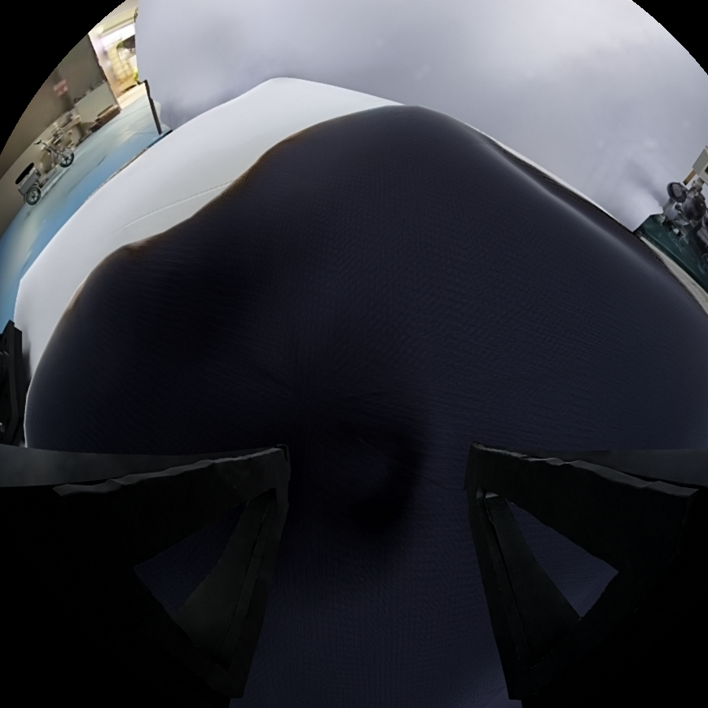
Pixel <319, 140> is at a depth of 19.6 cm.
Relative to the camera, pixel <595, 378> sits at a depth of 10.0 cm.
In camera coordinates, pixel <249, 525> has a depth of 5.8 cm.
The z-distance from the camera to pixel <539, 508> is 3.4 cm.
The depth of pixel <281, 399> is 10.8 cm.
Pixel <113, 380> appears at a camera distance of 11.5 cm.
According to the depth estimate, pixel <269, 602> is 7.8 cm from the camera.
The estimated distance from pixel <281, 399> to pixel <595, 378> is 13.9 cm.
